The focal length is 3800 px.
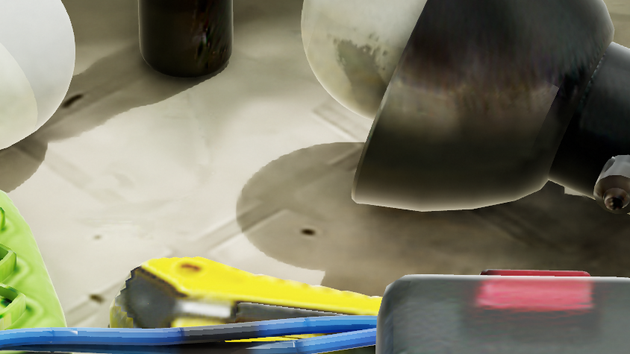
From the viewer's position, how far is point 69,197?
3.657ft

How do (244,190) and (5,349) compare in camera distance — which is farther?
(244,190)

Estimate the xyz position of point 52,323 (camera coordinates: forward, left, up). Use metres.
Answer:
(1.036, 0.071, -0.040)

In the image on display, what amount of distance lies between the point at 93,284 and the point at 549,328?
23.1cm

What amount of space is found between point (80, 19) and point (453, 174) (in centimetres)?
17.3

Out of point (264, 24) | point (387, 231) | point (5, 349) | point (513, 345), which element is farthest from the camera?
point (264, 24)

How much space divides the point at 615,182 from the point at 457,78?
0.172ft

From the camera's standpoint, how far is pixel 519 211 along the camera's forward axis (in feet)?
3.652

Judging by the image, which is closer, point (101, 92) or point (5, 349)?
point (5, 349)

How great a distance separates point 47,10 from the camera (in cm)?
110.8

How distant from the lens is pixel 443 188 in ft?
3.519

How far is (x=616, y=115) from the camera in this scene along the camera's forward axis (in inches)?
42.06

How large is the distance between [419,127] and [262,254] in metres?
0.069

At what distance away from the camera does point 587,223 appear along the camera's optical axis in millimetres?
1109

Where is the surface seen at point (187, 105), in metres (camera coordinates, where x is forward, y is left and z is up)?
(1.153, 0.039, 0.022)

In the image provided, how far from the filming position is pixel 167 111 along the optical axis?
1.150 m

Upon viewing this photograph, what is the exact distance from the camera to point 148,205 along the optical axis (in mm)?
1112
